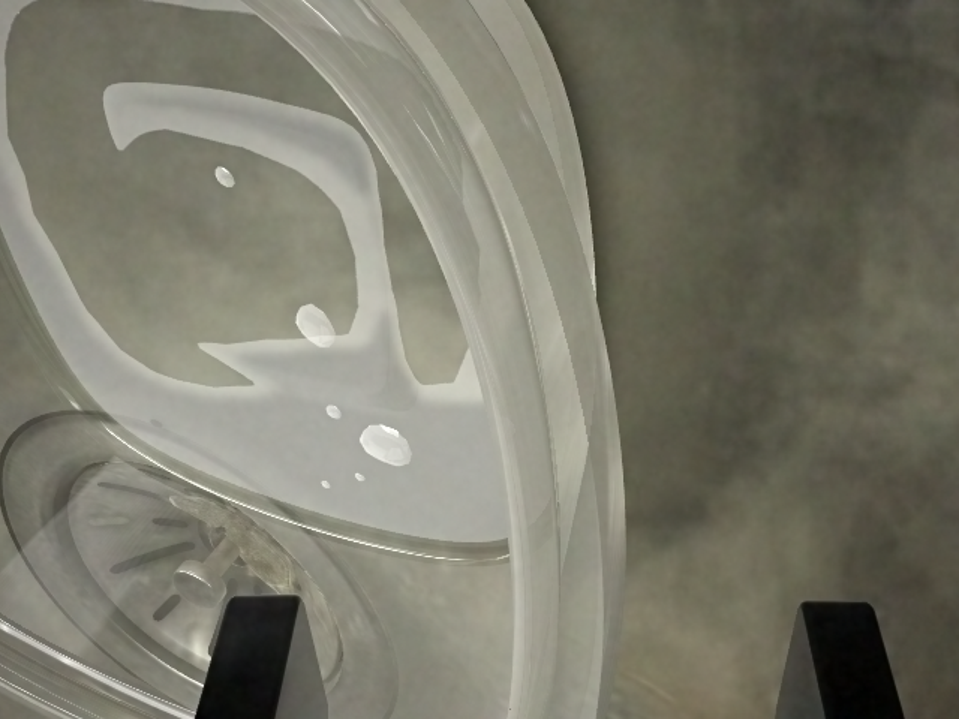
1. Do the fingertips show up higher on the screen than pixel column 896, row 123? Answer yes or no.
no
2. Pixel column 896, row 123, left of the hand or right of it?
right
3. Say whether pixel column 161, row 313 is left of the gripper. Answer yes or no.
yes
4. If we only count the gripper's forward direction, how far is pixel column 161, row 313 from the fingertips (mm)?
99 mm
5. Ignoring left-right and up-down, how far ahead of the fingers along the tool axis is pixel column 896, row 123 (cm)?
5.2 cm
